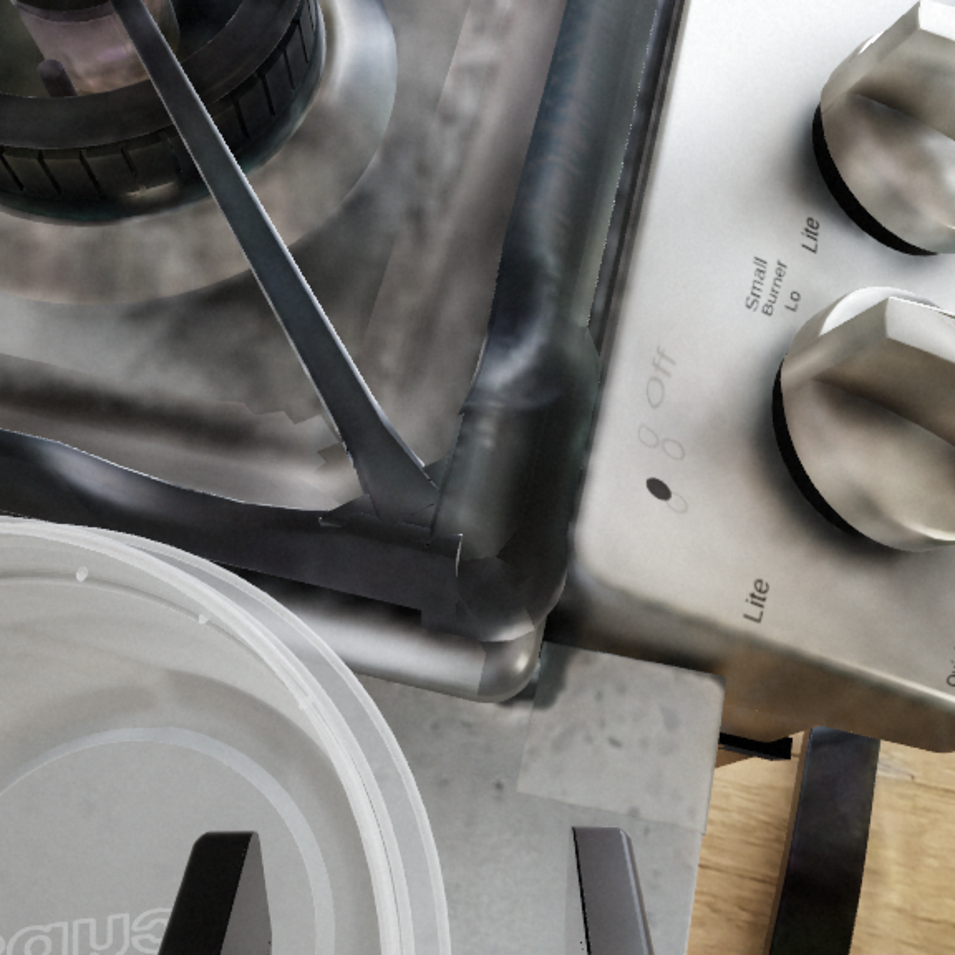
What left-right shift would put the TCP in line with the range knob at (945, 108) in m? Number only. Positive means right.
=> 0.102
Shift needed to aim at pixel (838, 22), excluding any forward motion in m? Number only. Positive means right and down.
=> [0.092, -0.088]
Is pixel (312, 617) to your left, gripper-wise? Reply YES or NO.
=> YES
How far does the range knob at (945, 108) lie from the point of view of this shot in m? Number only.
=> 0.190
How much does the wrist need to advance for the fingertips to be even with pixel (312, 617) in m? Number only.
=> 0.067
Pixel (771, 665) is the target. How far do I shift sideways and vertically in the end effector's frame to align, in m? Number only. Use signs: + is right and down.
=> [0.063, 0.020]
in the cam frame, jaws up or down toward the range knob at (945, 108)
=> up
